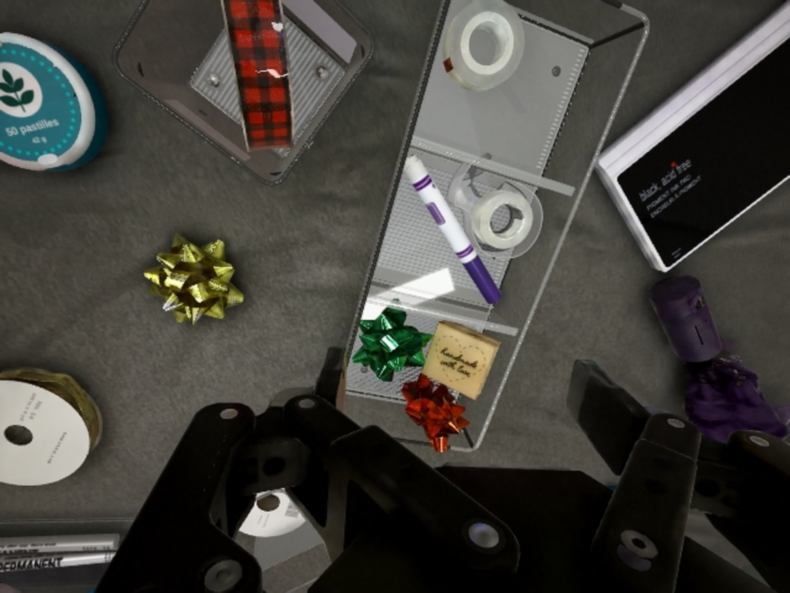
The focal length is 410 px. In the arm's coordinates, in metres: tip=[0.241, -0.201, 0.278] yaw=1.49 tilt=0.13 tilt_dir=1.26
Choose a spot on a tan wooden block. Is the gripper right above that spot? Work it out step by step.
Tan wooden block: pixel (453, 345)
Going straight down, the gripper lands at: (394, 256)
Offset right in the picture ≈ 0.051 m
Offset up in the picture ≈ -0.066 m
Picture right, in the arm's axes = (cos(yaw), sin(yaw)) = (cos(1.49), sin(1.49)) = (0.081, 0.997)
Picture up, in the arm's axes = (-sin(yaw), cos(yaw)) = (-0.997, 0.081)
Move = offset right × picture right + offset up × picture up = 0.051 × (0.081, 0.997) + (-0.066) × (-0.997, 0.081) = (0.070, 0.046) m
Goal = tip + move = (0.241, -0.201) + (0.070, 0.046) = (0.311, -0.155) m
Length of the move = √(0.070² + 0.046²) = 0.084 m
Lined up (within 0.02 m)? 0.084 ≥ 0.02, so no
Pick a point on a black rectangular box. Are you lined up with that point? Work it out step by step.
Black rectangular box: pixel (742, 119)
Going straight down, the gripper lands at: (394, 256)
Offset right in the picture ≈ 0.267 m
Offset up in the picture ≈ 0.125 m
Picture right, in the arm's axes = (cos(yaw), sin(yaw)) = (cos(1.49), sin(1.49)) = (0.081, 0.997)
Picture up, in the arm's axes = (-sin(yaw), cos(yaw)) = (-0.997, 0.081)
Move = offset right × picture right + offset up × picture up = 0.267 × (0.081, 0.997) + 0.125 × (-0.997, 0.081) = (-0.103, 0.276) m
Goal = tip + move = (0.241, -0.201) + (-0.103, 0.276) = (0.138, 0.075) m
Length of the move = √((-0.103)² + 0.276²) = 0.295 m
Lined up (within 0.02 m)? 0.295 ≥ 0.02, so no
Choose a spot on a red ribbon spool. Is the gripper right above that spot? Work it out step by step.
Red ribbon spool: pixel (264, 71)
Going straight down, the gripper lands at: (394, 256)
Offset right in the picture ≈ -0.084 m
Offset up in the picture ≈ 0.112 m
Picture right, in the arm's axes = (cos(yaw), sin(yaw)) = (cos(1.49), sin(1.49)) = (0.081, 0.997)
Picture up, in the arm's axes = (-sin(yaw), cos(yaw)) = (-0.997, 0.081)
Move = offset right × picture right + offset up × picture up = -0.084 × (0.081, 0.997) + 0.112 × (-0.997, 0.081) = (-0.118, -0.075) m
Goal = tip + move = (0.241, -0.201) + (-0.118, -0.075) = (0.123, -0.276) m
Length of the move = √((-0.118)² + (-0.075)²) = 0.140 m
Lined up (within 0.02 m)? 0.140 ≥ 0.02, so no
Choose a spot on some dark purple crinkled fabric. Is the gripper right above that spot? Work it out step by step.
Dark purple crinkled fabric: pixel (681, 300)
Going straight down, the gripper lands at: (394, 256)
Offset right in the picture ≈ 0.242 m
Offset up in the picture ≈ -0.020 m
Picture right, in the arm's axes = (cos(yaw), sin(yaw)) = (cos(1.49), sin(1.49)) = (0.081, 0.997)
Picture up, in the arm's axes = (-sin(yaw), cos(yaw)) = (-0.997, 0.081)
Move = offset right × picture right + offset up × picture up = 0.242 × (0.081, 0.997) + (-0.020) × (-0.997, 0.081) = (0.040, 0.240) m
Goal = tip + move = (0.241, -0.201) + (0.040, 0.240) = (0.281, 0.039) m
Length of the move = √(0.040² + 0.240²) = 0.243 m
Lined up (within 0.02 m)? 0.243 ≥ 0.02, so no
